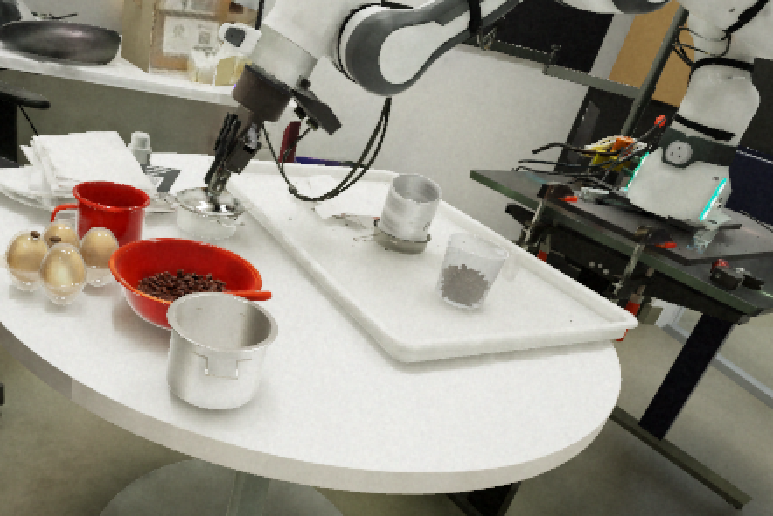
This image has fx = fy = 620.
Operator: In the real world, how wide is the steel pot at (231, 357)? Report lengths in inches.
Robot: 3.4in
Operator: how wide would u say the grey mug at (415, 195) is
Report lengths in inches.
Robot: 3.1in
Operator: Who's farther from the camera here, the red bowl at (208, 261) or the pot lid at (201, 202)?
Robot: the pot lid
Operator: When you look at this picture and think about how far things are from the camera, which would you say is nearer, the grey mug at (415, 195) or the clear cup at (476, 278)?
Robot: the clear cup
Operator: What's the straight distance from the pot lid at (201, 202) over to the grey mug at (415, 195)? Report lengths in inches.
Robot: 14.0in
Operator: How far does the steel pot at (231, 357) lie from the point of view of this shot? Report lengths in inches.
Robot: 21.0in
